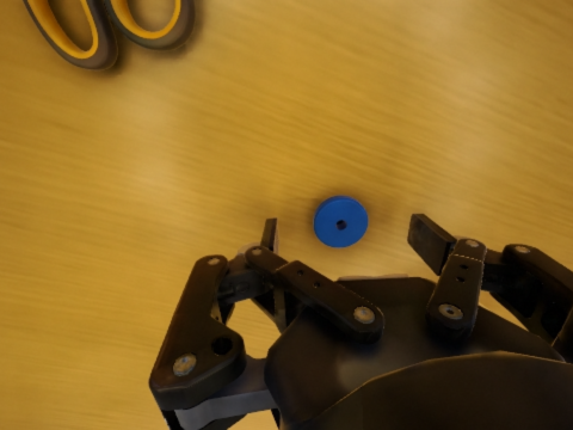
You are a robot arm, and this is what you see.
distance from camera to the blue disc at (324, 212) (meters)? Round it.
Approximately 0.16m.
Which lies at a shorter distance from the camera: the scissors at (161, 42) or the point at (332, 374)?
The point at (332, 374) is in front.
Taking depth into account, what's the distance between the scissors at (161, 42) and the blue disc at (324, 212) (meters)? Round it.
Estimated: 0.13m.
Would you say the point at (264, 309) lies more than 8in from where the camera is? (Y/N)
N
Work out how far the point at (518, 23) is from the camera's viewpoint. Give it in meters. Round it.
Roughly 0.12m.
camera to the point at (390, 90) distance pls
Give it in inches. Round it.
Estimated at 5in.
